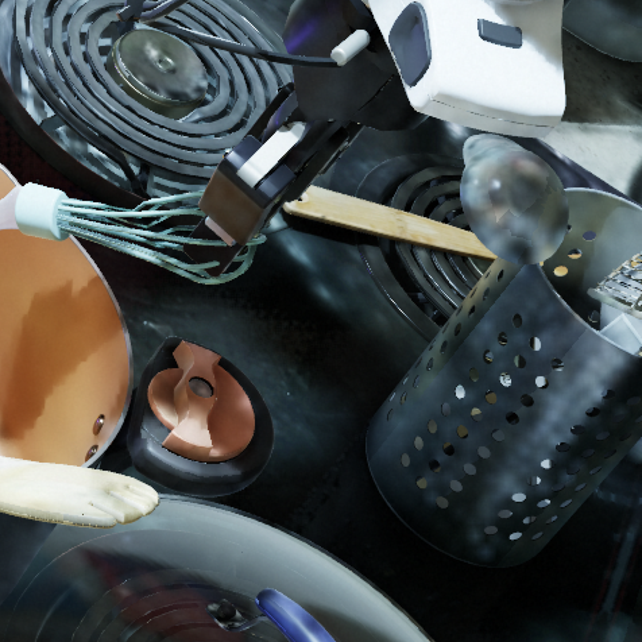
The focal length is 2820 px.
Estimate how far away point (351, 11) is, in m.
1.14
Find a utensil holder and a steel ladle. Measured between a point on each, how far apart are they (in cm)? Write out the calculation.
Utensil holder: at (557, 316), depth ≈ 142.7 cm
Steel ladle: at (510, 189), depth ≈ 140.1 cm
Gap in the image plane ≈ 6.8 cm
Depth gap = 142.7 - 140.1 = 2.6 cm
Straight-line distance = √(gap in the image plane² + depth gap²) = √(6.8² + 2.6²) = 7.3 cm
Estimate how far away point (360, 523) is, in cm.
152.1
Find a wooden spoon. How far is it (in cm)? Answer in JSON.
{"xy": [333, 208], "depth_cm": 166.4}
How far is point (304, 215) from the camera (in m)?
1.65
